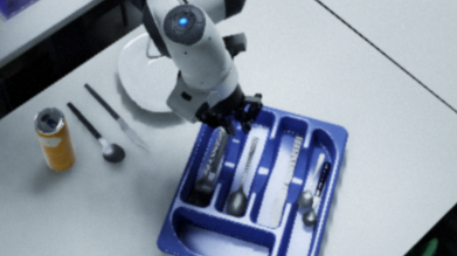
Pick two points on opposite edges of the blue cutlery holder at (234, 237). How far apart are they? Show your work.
Real size ≈ 28.2 cm
Edges: (184, 169), (329, 212)
Size in the image = √((329 - 184)² + (212 - 169)²) = 151 px
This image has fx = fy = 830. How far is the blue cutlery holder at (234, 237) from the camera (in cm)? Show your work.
Depth = focal length · real size / size in the image = 830 · 28.2 / 151 = 155.0 cm
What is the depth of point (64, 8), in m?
1.842
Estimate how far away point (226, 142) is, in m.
1.647
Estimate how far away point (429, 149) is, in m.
1.648
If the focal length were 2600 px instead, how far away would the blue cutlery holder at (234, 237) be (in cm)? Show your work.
Depth = focal length · real size / size in the image = 2600 · 28.2 / 151 = 485.6 cm
